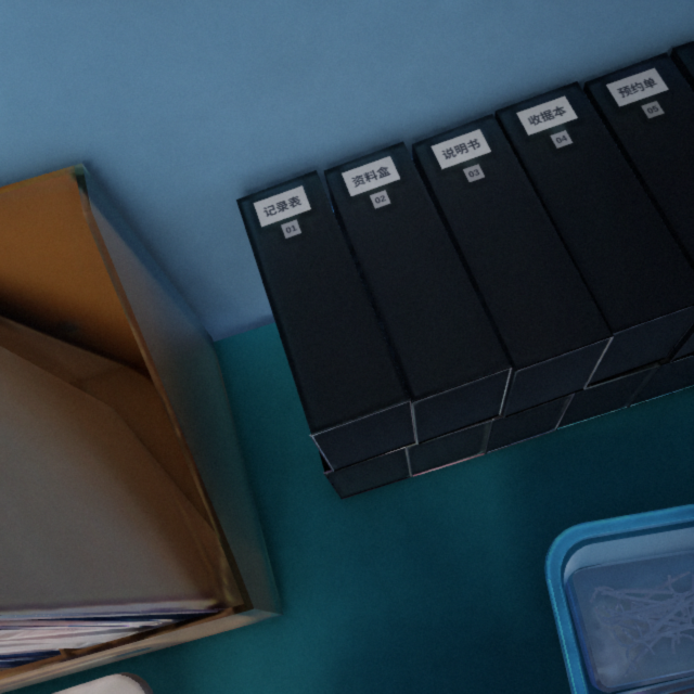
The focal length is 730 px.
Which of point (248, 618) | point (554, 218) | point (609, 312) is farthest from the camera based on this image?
point (248, 618)

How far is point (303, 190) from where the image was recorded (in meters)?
0.493

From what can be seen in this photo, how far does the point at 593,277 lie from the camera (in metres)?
0.444

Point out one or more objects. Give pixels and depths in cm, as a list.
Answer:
- magazine file box (172, 381): 47.7 cm
- black box (454, 442): 54.9 cm

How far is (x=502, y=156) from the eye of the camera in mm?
484

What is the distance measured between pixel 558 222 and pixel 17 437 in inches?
13.97

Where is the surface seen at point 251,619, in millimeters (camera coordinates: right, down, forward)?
(-72, 205, 549)

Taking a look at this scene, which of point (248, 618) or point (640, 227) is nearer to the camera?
point (640, 227)

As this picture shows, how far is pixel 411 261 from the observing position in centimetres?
46.3

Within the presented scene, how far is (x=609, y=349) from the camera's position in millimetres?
459

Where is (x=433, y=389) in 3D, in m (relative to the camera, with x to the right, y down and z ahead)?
(0.051, 0.025, 0.429)

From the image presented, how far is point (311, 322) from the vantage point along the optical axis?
0.455 metres

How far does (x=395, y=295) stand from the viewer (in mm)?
455

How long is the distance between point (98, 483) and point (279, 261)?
189 mm

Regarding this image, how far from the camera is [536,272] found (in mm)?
450

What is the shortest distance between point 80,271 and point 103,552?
0.207m

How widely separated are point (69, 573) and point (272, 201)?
0.855 feet

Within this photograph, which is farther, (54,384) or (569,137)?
(54,384)
